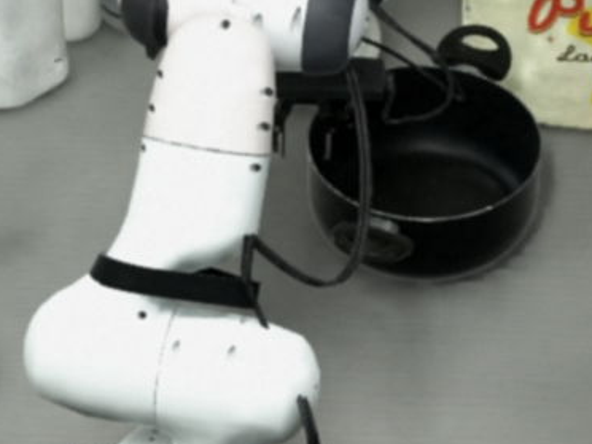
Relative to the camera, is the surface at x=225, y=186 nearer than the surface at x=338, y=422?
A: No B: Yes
B
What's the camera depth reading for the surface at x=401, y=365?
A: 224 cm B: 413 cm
B
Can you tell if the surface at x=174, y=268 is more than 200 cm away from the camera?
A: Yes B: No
A
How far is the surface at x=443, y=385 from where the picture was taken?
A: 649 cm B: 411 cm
B
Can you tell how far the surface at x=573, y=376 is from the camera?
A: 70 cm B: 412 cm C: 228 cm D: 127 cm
B
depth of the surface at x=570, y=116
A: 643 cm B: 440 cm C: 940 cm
B
